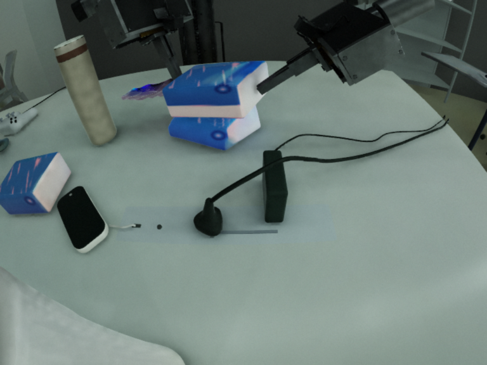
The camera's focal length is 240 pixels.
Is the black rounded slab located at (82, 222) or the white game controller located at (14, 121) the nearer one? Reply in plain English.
It looks like the black rounded slab is nearer.
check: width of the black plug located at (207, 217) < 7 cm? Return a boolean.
true
